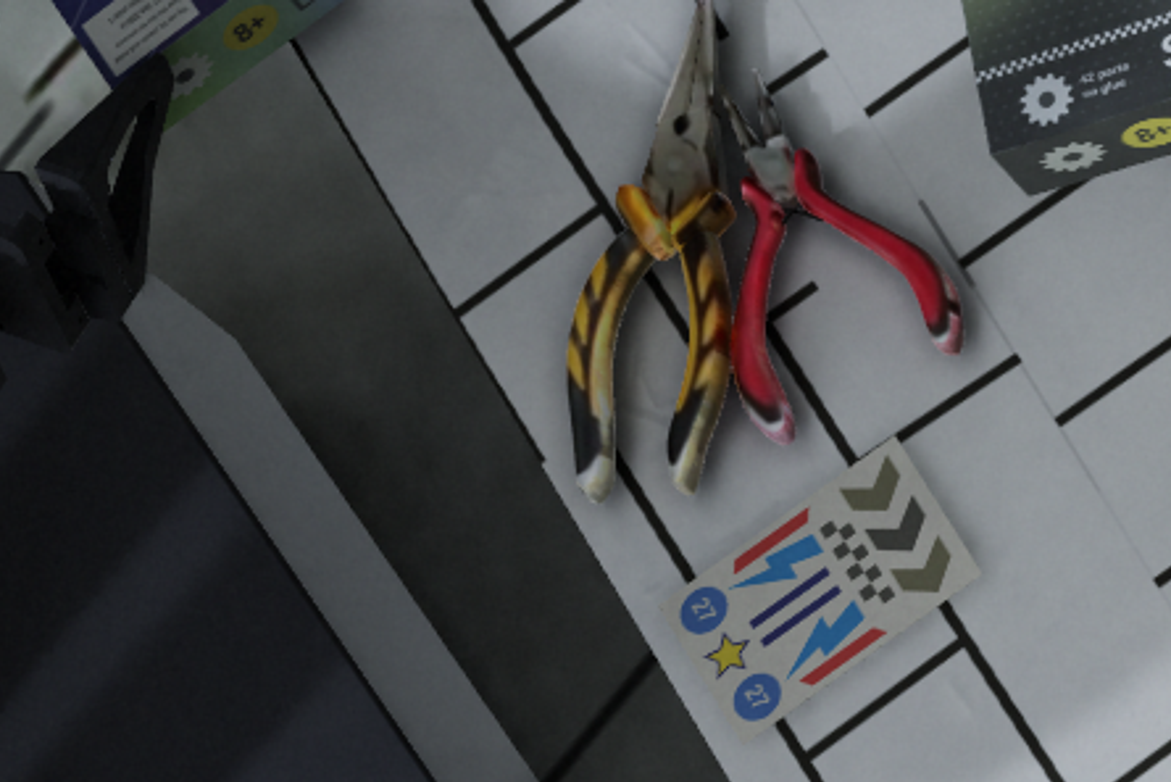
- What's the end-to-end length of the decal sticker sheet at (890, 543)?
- roughly 10 centimeters
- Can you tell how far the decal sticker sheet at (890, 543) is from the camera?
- roughly 324 centimeters
